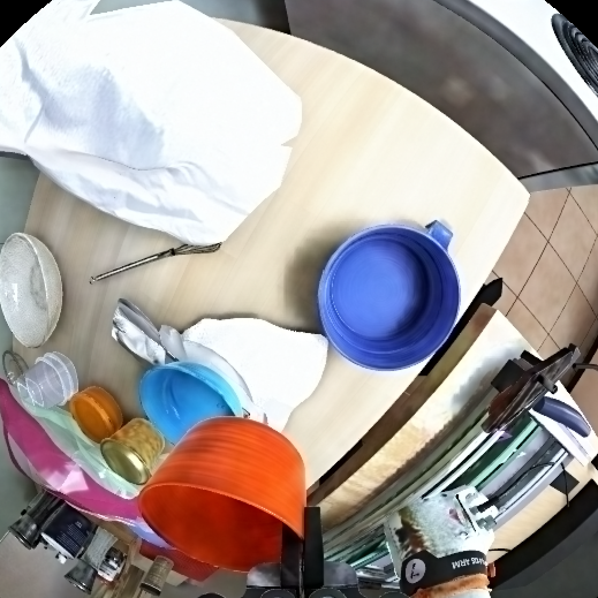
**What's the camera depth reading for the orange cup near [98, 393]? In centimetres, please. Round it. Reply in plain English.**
28cm.

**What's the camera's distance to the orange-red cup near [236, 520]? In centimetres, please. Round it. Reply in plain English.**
Somewhere near 12cm.

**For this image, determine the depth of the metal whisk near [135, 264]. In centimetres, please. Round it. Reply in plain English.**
Looks like 25cm.

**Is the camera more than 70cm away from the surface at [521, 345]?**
No.

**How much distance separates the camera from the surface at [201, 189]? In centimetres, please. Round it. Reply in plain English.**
Depth: 18cm.

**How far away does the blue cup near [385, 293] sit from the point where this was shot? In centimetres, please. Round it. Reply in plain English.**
The depth is 24cm.

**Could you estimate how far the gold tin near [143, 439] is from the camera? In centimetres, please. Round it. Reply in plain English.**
Roughly 26cm.

